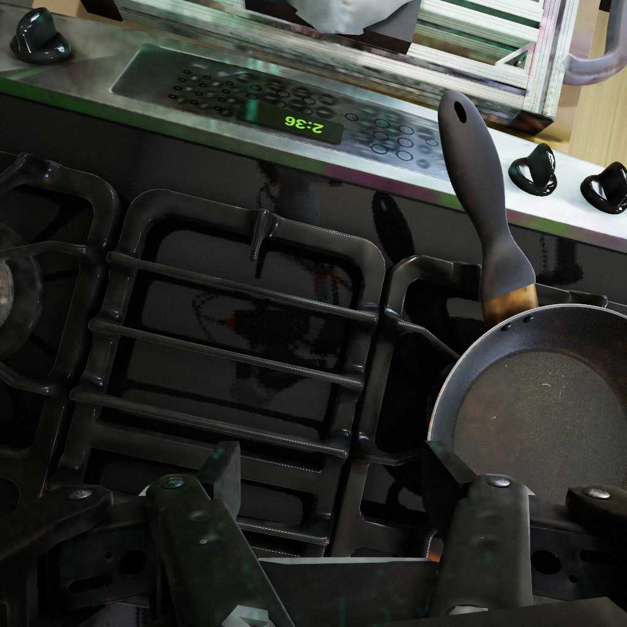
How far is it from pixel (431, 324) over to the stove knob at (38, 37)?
About 413 mm

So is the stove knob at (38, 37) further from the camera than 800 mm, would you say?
No

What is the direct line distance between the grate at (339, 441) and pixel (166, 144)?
About 283 mm

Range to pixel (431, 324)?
About 396 mm

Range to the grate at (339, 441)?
About 344 mm

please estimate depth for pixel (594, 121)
About 1402 mm

